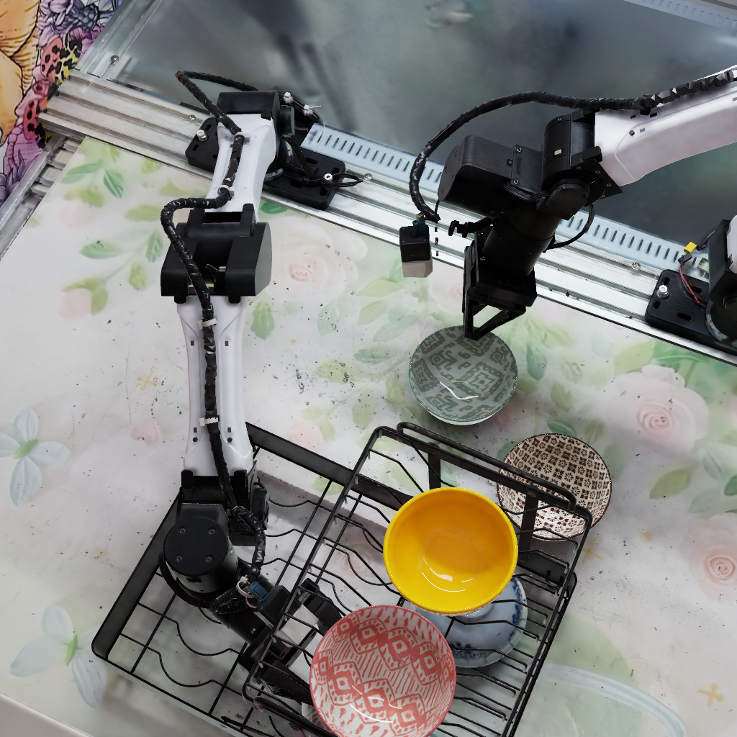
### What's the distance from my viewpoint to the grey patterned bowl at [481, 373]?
1.34 m

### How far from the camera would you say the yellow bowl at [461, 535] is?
1.04 m

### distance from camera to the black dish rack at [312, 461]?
1.26 m

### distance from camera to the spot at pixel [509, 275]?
1.22 m

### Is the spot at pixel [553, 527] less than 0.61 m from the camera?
no

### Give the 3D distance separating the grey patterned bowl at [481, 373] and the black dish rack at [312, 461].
0.22 m

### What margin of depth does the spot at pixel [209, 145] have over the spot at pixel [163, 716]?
0.32 m

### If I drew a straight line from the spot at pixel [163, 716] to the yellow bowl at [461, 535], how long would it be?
0.38 m

